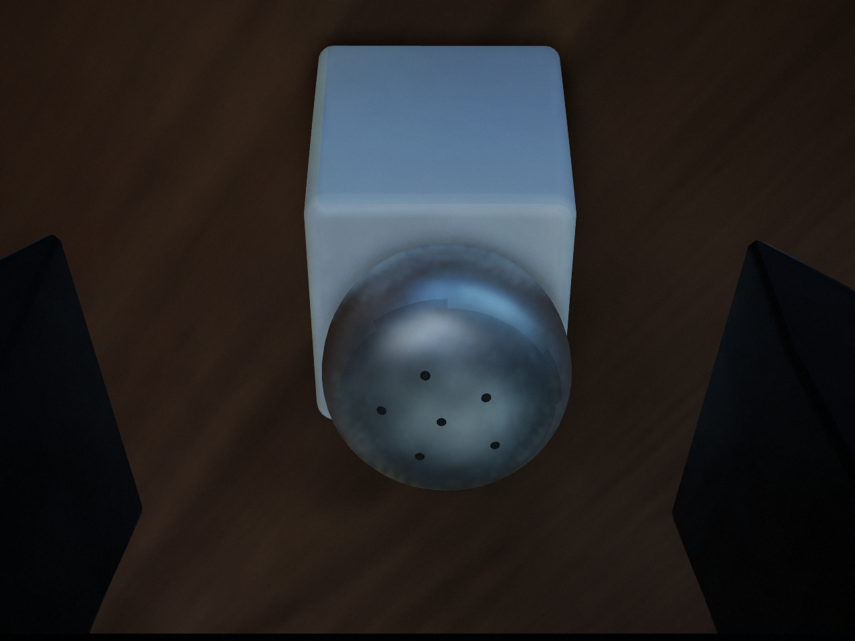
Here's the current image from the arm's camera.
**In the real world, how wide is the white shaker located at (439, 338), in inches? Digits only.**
1.1

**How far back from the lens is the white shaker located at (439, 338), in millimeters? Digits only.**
89

